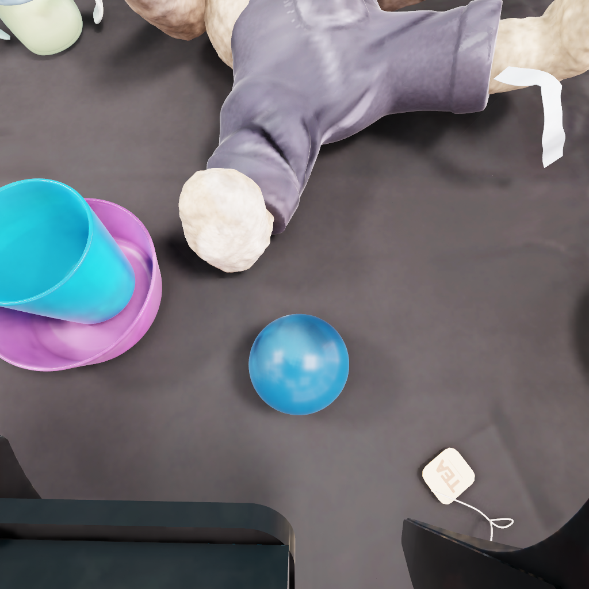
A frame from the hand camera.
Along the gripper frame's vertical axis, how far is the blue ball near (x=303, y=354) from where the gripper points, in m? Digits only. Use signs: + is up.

0.03

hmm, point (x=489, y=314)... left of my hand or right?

right

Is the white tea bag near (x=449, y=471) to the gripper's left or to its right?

right

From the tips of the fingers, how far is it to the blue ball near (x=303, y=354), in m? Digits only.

0.09

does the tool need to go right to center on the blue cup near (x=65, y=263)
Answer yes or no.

No.

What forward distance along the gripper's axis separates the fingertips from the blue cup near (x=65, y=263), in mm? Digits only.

161

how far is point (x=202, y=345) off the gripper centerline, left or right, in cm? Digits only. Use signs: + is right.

-7

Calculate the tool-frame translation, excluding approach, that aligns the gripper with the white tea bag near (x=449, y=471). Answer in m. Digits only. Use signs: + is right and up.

(0.09, -0.05)

